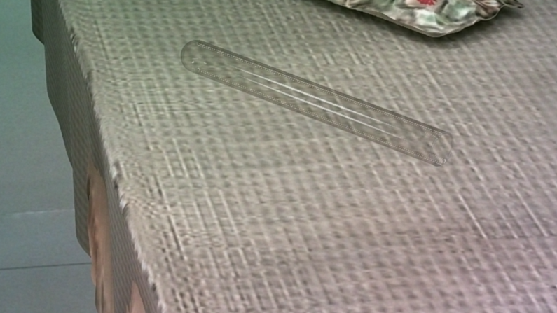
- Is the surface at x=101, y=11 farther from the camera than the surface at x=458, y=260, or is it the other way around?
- the surface at x=101, y=11
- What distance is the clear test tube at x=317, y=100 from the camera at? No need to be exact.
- 4 feet
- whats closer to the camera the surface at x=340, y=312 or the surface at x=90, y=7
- the surface at x=340, y=312
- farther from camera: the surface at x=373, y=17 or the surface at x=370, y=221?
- the surface at x=373, y=17
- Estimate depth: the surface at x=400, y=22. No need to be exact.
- 5 feet
